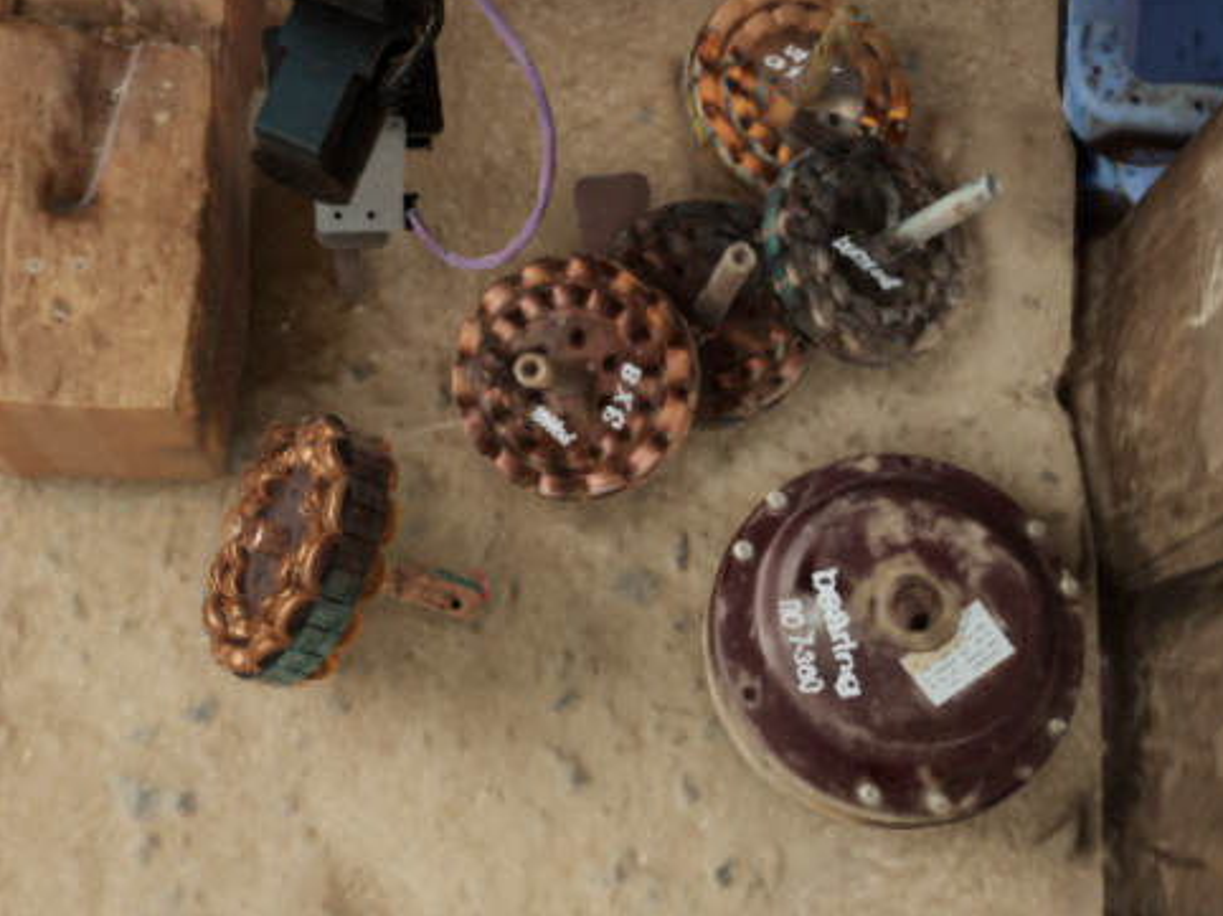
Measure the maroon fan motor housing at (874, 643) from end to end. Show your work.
Real span: about 24.9 cm
Opposite edges: (702, 643), (1082, 643)
Span in pixels = 1082 - 702 = 380 px
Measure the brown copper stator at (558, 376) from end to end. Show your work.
Real span: about 16.2 cm
Opposite edges: (452, 376), (700, 376)
Span in pixels = 700 - 452 = 248 px
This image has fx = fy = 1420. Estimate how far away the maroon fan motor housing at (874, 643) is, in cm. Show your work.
Depth = focal length * real span / span in pixels = 1420 * 24.9 / 380 = 93.0 cm
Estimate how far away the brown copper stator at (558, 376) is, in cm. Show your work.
Depth = focal length * real span / span in pixels = 1420 * 16.2 / 248 = 92.8 cm
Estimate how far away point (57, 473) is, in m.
0.919
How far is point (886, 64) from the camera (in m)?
1.061
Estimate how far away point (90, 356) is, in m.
0.829
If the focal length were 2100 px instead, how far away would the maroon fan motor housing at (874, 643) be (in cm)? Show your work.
Depth = focal length * real span / span in pixels = 2100 * 24.9 / 380 = 137.6 cm
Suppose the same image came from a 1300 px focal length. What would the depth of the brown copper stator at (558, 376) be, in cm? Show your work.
Depth = focal length * real span / span in pixels = 1300 * 16.2 / 248 = 84.9 cm
